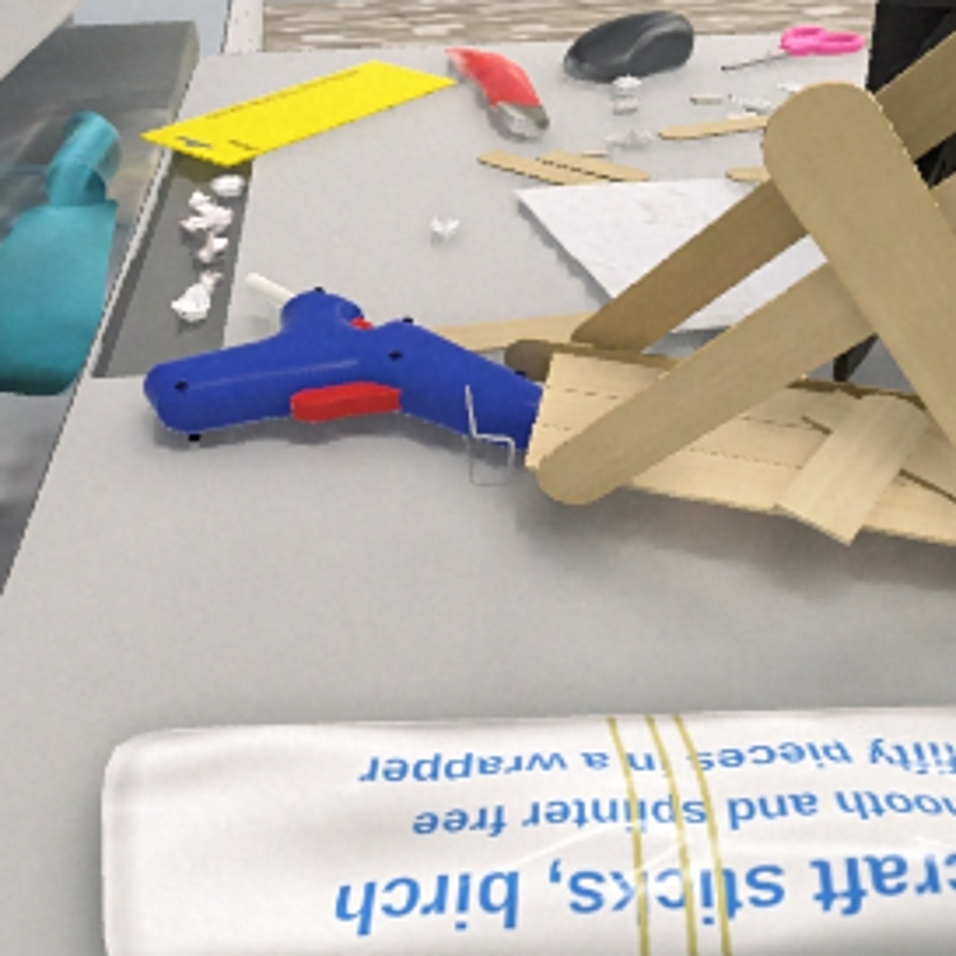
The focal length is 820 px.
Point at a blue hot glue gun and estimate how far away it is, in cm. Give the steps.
Location: (218, 390)
Opposite edges: (202, 353), (539, 406)
Apparent size = sqrt((539 - 202)^2 + (406 - 353)^2) = 341 px
True size ≈ 10.8 cm
Distance from the camera = focal length * true size / apparent size = 820 * 10.8 / 341 = 26.0 cm
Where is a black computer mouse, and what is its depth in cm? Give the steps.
Location: (660, 50)
Opposite edges: (564, 58), (692, 37)
Apparent size = sqrt((692 - 564)^2 + (58 - 37)^2) = 130 px
True size ≈ 9.1 cm
Distance from the camera = focal length * true size / apparent size = 820 * 9.1 / 130 = 57.4 cm
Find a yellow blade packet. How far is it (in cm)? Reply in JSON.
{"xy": [285, 127], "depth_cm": 49.7}
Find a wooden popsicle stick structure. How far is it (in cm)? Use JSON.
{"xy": [765, 407], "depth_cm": 23.7}
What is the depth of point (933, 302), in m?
0.157
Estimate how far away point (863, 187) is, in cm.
14.7
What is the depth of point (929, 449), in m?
0.222
